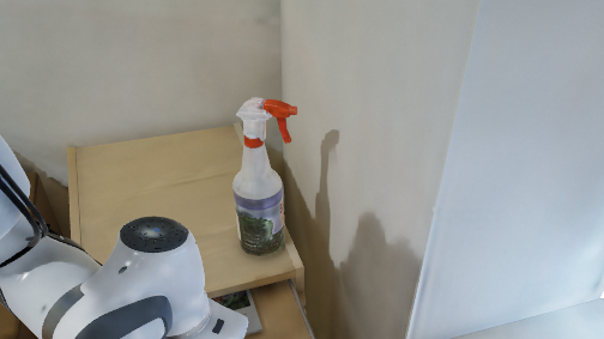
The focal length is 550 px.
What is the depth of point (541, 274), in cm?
84.8
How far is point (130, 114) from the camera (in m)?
1.258
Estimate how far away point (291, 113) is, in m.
0.849
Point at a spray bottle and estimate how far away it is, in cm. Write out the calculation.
Position in the image: (260, 197)
Edges: (233, 200), (282, 198)
Apparent span = sqrt((282 - 233)**2 + (200 - 198)**2) = 49 px
Real span ~ 8.5 cm
Depth = focal length * real span / apparent span = 550 * 8.5 / 49 = 95.4 cm
